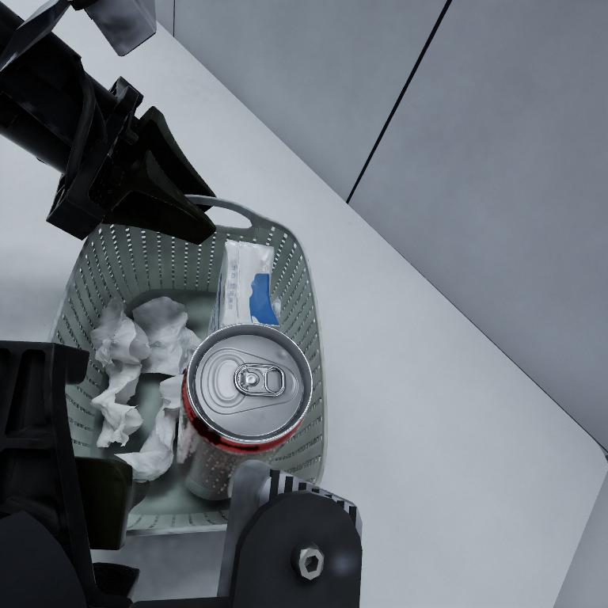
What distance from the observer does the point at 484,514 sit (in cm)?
31.7

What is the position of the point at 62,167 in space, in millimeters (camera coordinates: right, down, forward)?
(-139, -79, 221)

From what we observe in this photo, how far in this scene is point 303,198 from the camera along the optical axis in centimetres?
47.6

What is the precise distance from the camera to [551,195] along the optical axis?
0.326 metres

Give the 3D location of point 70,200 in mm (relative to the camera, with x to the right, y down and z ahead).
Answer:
(-114, -51, 188)

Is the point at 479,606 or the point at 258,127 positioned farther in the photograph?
the point at 258,127

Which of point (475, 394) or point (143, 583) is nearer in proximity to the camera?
point (143, 583)

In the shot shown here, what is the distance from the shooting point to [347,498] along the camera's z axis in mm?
294

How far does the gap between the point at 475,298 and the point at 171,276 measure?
316mm

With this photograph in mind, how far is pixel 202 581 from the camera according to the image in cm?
24.2

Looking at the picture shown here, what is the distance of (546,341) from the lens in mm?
385

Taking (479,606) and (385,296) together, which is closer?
(479,606)

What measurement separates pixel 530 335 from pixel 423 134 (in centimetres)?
23.1

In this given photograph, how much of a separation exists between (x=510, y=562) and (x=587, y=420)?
175mm

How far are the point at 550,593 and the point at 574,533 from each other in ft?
0.193

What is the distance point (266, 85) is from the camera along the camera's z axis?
0.508 meters

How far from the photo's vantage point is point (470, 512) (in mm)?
315
